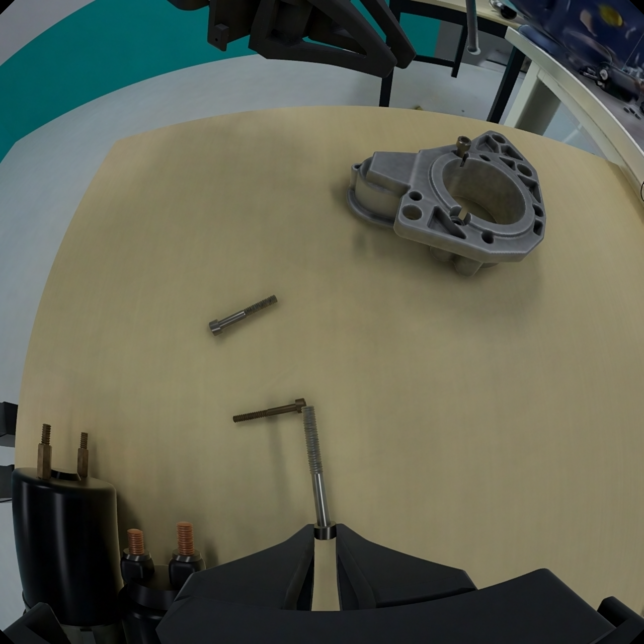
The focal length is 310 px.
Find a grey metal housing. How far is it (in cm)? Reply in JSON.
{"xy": [503, 178], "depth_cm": 16.2}
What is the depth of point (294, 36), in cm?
12.3
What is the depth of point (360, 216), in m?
0.18
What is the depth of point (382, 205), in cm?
17.5
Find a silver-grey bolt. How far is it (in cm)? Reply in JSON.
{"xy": [323, 522], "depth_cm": 10.0}
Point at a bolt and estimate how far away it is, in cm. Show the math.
Pixel: (237, 317)
Edge pixels: (210, 330), (276, 297)
Size in the image = √((276 - 210)² + (330 - 297)²) = 74 px
Actual size ≈ 4.0 cm
Distance = focal length · actual size / size in the image = 310 · 4.0 / 74 = 16.8 cm
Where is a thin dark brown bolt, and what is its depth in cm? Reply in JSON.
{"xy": [288, 407], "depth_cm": 14.4}
